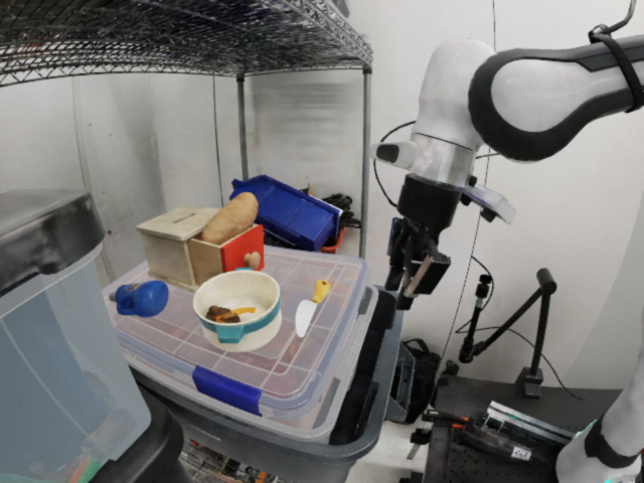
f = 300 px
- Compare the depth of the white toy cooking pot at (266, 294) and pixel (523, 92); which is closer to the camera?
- Looks like pixel (523, 92).
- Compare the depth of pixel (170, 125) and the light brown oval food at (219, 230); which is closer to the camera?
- Looks like the light brown oval food at (219, 230).
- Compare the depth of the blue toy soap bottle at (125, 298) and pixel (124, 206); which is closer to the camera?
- Looks like the blue toy soap bottle at (125, 298).
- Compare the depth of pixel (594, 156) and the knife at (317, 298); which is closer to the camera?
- Looks like the knife at (317, 298).
